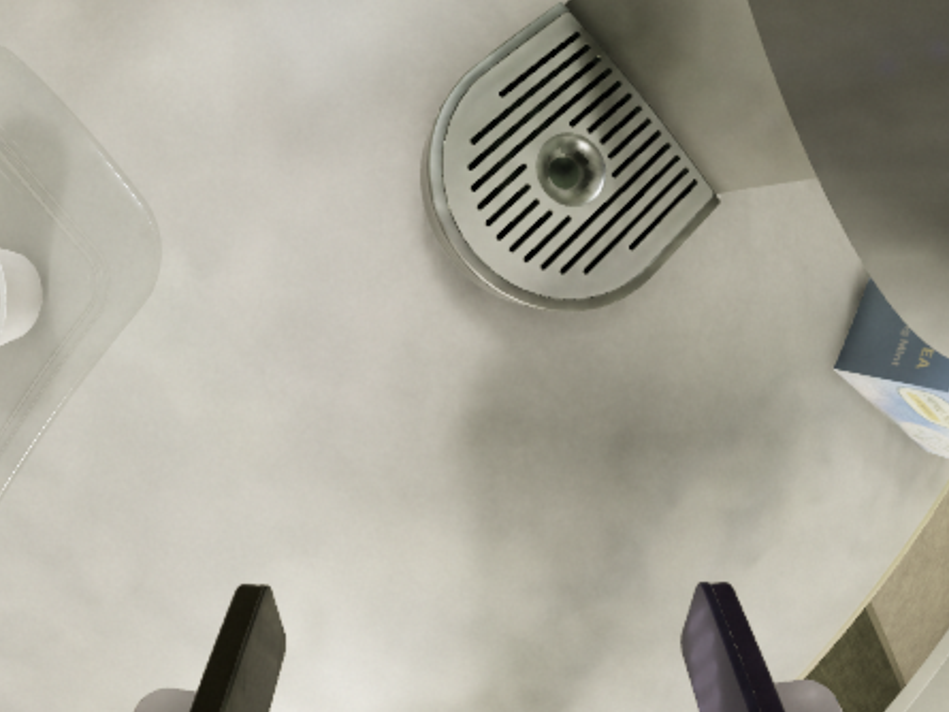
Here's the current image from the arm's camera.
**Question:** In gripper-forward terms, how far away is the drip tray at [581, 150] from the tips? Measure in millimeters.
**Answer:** 139 mm

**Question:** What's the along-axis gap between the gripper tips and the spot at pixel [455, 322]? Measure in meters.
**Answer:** 0.135 m

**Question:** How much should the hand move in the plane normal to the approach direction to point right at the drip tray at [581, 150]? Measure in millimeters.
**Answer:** right 37 mm, up 79 mm

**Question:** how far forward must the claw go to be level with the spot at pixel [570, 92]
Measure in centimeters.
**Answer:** 14.2 cm

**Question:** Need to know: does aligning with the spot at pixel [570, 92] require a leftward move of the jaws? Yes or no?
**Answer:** no

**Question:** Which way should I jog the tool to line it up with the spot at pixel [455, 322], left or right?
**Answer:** left

